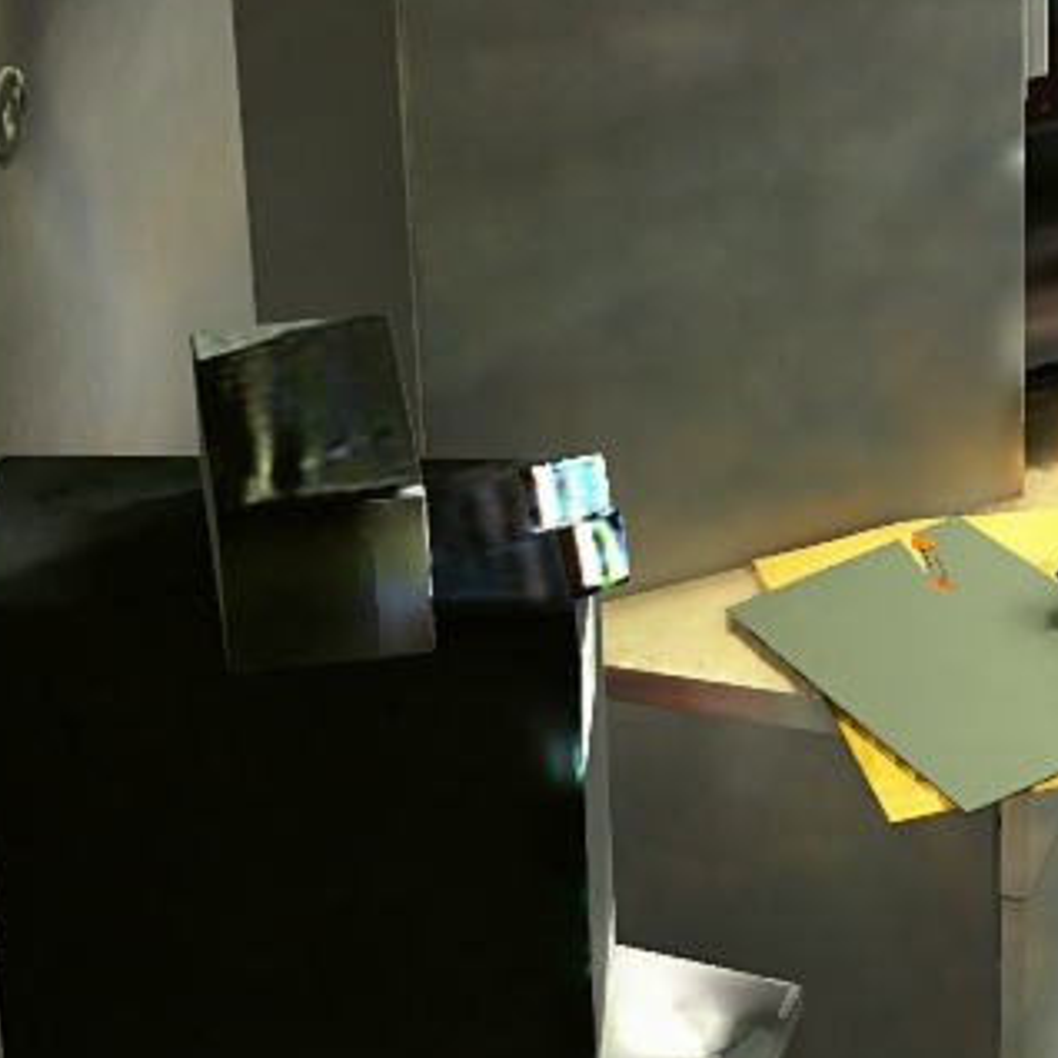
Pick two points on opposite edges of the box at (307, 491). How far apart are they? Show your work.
Actual size ~ 13.4 cm
Edges: (206, 503), (421, 479)
Apparent size = sqrt((421 - 206)**2 + (503 - 479)**2) = 216 px
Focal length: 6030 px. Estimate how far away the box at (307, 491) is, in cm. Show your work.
Depth = focal length * actual size / apparent size = 6030 * 13.4 / 216 = 374.1 cm
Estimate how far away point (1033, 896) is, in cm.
426.7
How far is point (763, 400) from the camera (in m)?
4.256
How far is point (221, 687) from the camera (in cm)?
387.4
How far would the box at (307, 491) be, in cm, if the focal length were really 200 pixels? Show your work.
Depth = focal length * actual size / apparent size = 200 * 13.4 / 216 = 12.4 cm
